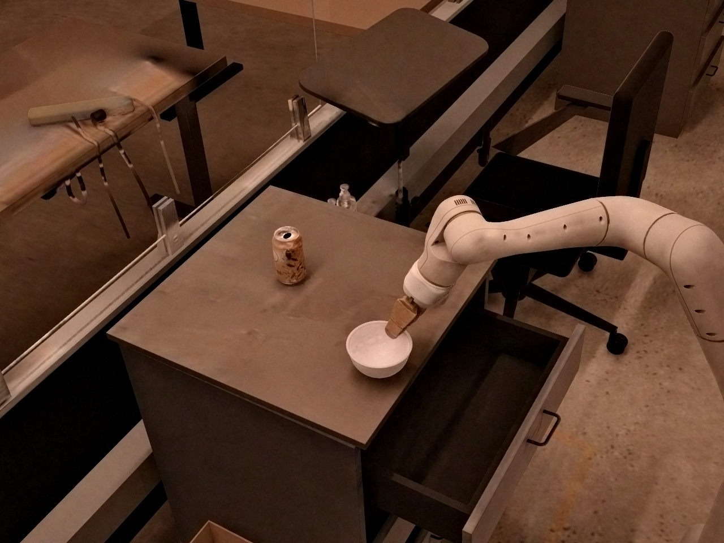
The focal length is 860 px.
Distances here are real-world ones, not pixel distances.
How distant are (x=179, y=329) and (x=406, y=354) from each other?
19.63 inches

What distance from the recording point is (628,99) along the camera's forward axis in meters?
2.125

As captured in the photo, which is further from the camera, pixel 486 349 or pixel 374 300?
pixel 486 349

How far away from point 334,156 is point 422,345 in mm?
1066

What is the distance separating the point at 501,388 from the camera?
1.940 meters

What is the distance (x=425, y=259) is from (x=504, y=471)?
0.440 meters

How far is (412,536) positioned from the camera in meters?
2.114

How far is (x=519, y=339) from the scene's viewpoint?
197.0 cm

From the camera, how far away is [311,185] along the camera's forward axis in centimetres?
257.7

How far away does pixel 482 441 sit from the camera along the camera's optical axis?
1.828 metres

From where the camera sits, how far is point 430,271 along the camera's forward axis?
1528 mm

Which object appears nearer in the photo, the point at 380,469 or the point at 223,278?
the point at 380,469

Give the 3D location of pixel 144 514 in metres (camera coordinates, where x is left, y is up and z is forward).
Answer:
(0.591, -0.660, 2.329)

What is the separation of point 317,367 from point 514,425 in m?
0.416

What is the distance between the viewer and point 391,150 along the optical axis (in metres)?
2.987

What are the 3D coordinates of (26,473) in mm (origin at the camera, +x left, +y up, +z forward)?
(732, -440, 1871)

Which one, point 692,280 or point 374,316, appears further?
point 374,316

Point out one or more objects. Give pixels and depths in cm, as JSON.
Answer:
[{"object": "small side table", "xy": [403, 57], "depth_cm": 240.6}, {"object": "office chair", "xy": [519, 178], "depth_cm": 282.3}, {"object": "white bowl", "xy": [387, 350], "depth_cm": 169.4}, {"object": "orange patterned can", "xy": [291, 237], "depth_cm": 181.9}]
